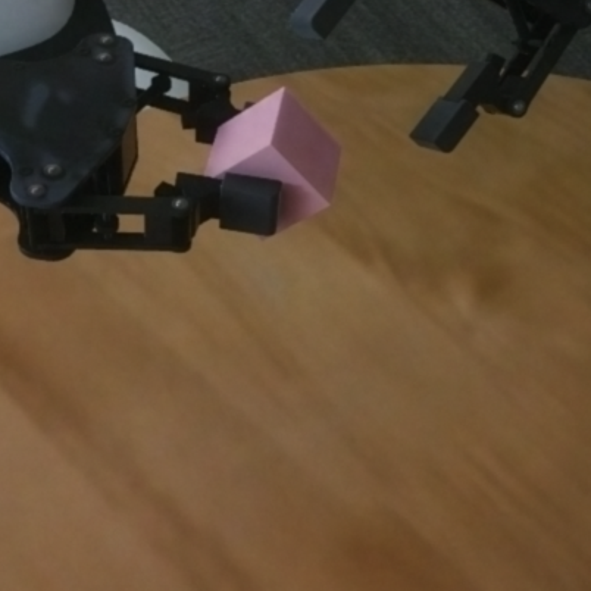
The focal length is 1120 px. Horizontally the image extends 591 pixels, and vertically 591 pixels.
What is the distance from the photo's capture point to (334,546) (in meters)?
0.415

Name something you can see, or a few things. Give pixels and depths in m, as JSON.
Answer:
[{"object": "pink building block", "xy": [262, 141], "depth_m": 0.342}]

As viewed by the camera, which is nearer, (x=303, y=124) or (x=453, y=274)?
(x=303, y=124)

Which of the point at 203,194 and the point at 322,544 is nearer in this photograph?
the point at 203,194

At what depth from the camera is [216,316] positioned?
0.476 metres

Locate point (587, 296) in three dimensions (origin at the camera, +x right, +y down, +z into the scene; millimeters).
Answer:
(126, 0, 484)

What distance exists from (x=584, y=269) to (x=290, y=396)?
0.474 feet

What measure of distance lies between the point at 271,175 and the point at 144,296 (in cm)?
15.2

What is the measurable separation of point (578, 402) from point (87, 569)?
0.202 metres

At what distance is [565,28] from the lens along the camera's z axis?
1.237 feet

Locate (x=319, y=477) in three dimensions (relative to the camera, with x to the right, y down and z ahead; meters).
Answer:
(0.009, 0.069, 0.432)

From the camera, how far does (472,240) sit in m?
0.502

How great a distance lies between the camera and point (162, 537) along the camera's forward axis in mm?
417

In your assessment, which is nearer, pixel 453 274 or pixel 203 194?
pixel 203 194

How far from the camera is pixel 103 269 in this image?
49.1 centimetres

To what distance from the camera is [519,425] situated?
0.446 m

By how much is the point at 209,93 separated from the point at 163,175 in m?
0.145

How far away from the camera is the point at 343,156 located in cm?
53.3
